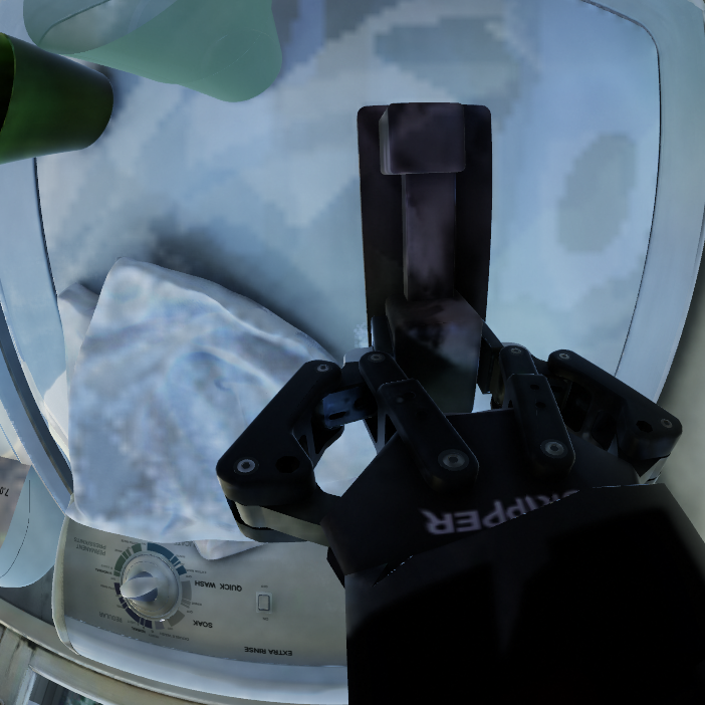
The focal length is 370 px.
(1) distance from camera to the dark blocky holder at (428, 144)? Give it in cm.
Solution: 11 cm
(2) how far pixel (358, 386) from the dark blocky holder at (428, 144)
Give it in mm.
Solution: 84 mm
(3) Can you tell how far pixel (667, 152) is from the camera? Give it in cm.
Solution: 20 cm
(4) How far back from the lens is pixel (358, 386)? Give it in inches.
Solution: 5 in
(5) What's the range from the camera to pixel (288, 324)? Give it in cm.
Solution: 25 cm
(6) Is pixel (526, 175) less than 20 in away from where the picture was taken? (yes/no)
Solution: Yes
